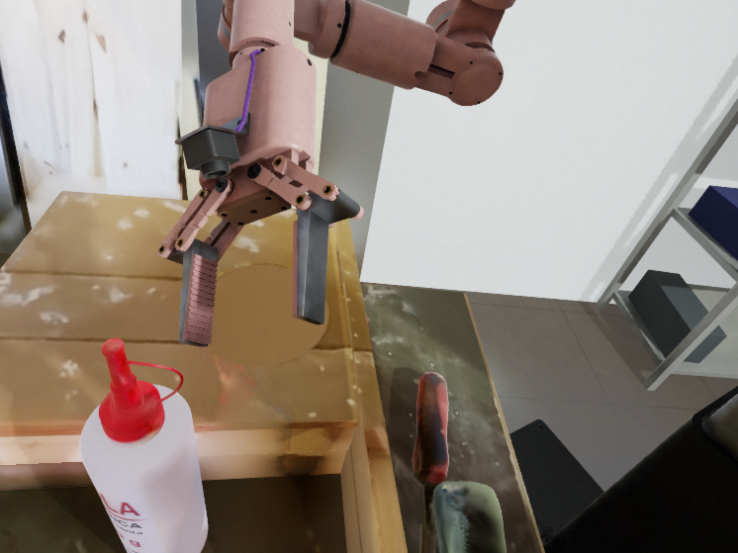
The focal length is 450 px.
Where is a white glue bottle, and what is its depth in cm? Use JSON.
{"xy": [151, 531], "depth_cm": 28.7}
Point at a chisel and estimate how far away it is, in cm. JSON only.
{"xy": [434, 403], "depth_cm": 46.8}
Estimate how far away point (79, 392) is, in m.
0.329
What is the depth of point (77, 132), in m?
1.020
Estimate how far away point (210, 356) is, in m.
0.369
